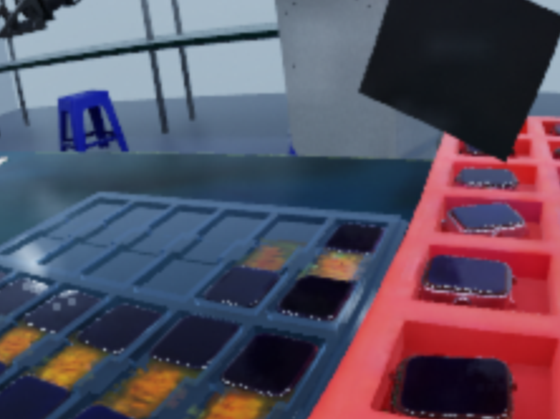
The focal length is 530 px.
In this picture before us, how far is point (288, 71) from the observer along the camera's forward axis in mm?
750

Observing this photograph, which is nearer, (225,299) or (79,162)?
(225,299)

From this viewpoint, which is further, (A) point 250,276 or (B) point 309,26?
(B) point 309,26

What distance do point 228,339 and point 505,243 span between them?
0.15 meters

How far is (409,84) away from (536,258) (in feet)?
0.70

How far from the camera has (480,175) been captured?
36.0cm

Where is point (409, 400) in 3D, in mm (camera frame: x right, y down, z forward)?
(46, 64, 169)

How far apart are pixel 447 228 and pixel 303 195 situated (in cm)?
14.2

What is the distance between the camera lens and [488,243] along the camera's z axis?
10.38 inches

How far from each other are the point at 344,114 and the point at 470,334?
0.54 metres

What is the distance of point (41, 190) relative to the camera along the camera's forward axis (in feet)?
1.65

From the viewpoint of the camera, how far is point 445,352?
208mm

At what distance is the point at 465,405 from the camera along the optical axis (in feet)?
0.53

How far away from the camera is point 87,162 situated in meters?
0.59

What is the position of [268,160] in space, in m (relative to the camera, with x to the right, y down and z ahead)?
(-0.011, -0.049, 0.529)

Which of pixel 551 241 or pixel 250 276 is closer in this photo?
pixel 551 241

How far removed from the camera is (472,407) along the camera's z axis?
0.528ft
